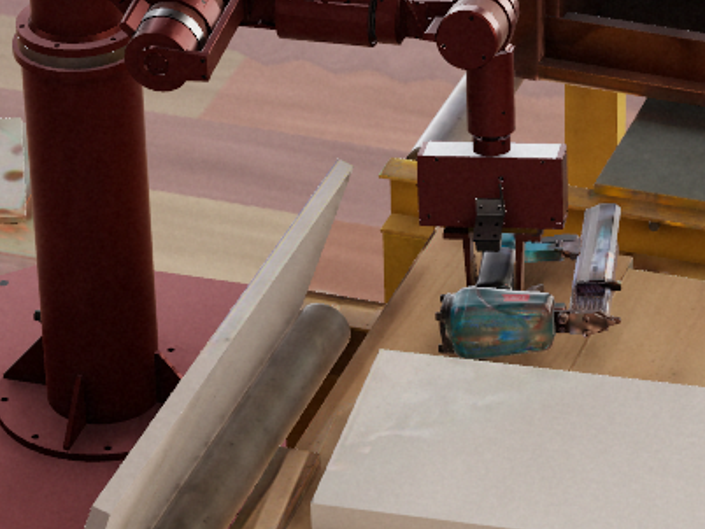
The real-world distance between the spot at pixel (688, 114) and the whitish strip at (4, 148) is approximately 4.7 ft.
Depth comparison of the whitish strip at (4, 148) and the white panel at (476, 486): the farther is the whitish strip.
In the comparison between the spot at pixel (472, 396) and the spot at pixel (688, 114), the closer to the camera is the spot at pixel (472, 396).
In the real scene, the white panel at (476, 486) and the spot at pixel (474, 233) are separated by 1.1 ft, point to point.
